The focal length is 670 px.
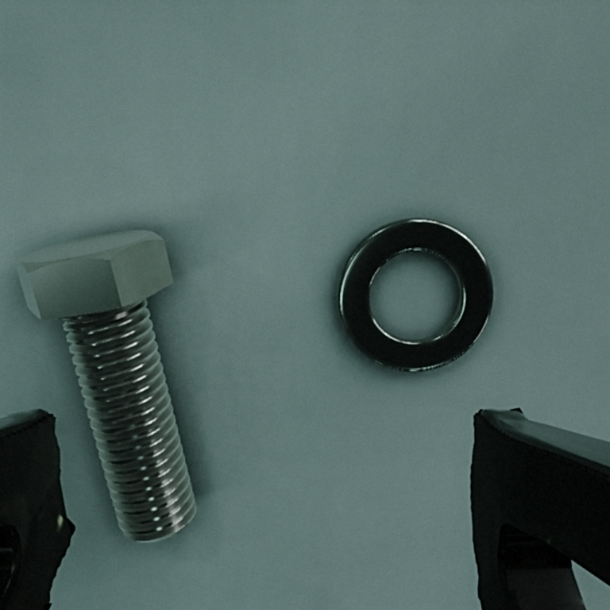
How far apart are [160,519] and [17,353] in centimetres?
5.1

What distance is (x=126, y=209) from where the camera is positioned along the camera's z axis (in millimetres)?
151

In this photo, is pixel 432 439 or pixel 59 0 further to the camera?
pixel 432 439

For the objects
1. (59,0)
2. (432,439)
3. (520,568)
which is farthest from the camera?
(432,439)

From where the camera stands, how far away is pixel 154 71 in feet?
0.478

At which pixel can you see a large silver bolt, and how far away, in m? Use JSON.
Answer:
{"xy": [129, 268], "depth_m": 0.130}

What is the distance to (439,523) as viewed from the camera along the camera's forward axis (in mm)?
167

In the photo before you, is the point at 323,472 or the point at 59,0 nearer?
the point at 59,0

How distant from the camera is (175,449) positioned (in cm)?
14.8

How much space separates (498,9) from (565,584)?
122 mm

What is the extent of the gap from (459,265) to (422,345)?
20mm

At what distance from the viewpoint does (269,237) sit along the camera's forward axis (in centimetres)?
15.3

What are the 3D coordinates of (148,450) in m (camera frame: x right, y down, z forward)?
(-0.033, 0.031, 0.143)

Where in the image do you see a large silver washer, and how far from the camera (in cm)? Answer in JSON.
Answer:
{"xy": [422, 358], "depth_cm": 15.5}

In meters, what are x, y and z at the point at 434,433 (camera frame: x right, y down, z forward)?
(0.031, 0.031, 0.163)

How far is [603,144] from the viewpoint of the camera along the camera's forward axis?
15.0cm

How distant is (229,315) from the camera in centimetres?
15.6

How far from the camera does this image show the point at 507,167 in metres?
0.151

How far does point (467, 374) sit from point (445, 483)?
0.092 ft
